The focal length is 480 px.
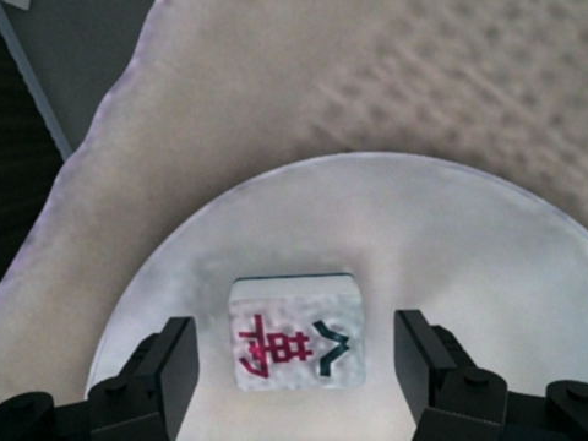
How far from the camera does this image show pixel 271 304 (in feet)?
0.484

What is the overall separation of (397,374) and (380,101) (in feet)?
0.283

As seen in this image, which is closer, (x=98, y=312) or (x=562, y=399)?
(x=562, y=399)

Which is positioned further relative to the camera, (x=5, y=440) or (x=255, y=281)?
(x=255, y=281)

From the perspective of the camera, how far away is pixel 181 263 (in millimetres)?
159

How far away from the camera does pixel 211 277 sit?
0.536 feet

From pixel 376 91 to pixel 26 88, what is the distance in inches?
30.06

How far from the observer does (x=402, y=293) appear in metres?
0.169

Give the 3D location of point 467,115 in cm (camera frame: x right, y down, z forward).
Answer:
(5.6, -3.4, 16.0)

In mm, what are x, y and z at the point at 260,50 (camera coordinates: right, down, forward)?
(-11, -55, 156)

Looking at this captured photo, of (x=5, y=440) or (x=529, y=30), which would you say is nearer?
(x=5, y=440)

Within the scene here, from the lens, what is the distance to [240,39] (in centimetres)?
15.5

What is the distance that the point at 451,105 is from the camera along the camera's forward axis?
0.524 ft

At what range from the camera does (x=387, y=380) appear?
17.6cm

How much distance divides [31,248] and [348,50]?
0.131m

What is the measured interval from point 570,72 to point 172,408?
0.156m

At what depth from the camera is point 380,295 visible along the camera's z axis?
16.9 centimetres
